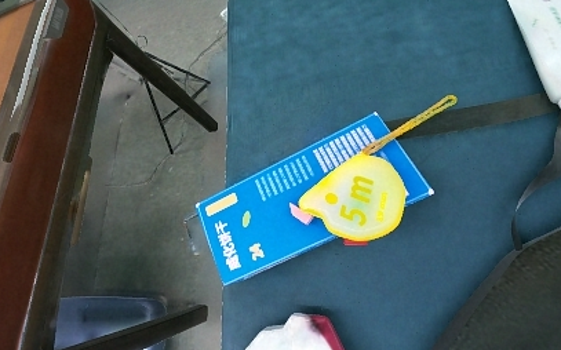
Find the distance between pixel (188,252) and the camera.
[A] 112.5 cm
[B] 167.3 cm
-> [A] 112.5 cm
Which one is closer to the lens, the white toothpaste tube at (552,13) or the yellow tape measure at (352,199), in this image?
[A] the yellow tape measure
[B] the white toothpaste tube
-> [A] the yellow tape measure
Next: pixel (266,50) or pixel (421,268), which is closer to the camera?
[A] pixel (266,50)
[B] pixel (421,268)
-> [B] pixel (421,268)
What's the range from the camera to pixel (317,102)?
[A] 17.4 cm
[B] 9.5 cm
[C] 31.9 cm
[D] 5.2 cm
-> [C] 31.9 cm
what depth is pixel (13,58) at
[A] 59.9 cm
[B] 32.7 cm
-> [A] 59.9 cm
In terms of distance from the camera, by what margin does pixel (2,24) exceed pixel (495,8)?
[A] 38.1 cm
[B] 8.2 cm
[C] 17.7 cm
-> [A] 38.1 cm
